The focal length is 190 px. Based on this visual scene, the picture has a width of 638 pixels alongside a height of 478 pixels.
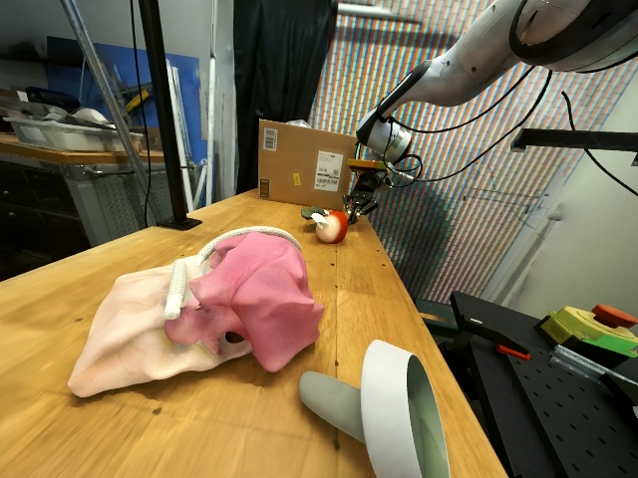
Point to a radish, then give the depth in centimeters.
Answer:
[334, 230], 49.4 centimeters

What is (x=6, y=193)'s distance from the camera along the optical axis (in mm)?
821

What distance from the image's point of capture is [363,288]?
0.358 meters

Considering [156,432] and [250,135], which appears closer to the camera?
[156,432]

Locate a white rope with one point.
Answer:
(180, 270)

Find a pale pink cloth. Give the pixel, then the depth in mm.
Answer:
[125, 320], 174 mm

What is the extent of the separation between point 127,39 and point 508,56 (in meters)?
2.013

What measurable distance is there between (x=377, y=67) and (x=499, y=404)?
54.98 inches

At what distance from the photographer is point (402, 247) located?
1366 mm

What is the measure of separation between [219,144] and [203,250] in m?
1.404

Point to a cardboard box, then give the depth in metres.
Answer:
[304,159], 0.770 metres

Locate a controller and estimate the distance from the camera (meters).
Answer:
(415, 439), 0.129 meters

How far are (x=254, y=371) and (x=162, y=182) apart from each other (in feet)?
4.321

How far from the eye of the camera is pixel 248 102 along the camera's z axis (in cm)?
105.6

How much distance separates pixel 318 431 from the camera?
0.161 meters

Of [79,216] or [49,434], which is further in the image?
[79,216]

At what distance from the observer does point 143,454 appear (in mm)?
135

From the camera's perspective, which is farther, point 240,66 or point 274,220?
point 240,66

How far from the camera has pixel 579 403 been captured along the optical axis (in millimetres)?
259

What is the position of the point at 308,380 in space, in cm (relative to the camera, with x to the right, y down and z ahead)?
(-1.0, 13.1, 17.2)

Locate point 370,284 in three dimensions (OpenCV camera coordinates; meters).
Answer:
(0.102, 0.090, 0.374)

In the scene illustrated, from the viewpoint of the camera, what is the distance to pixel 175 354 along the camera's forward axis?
0.564 feet
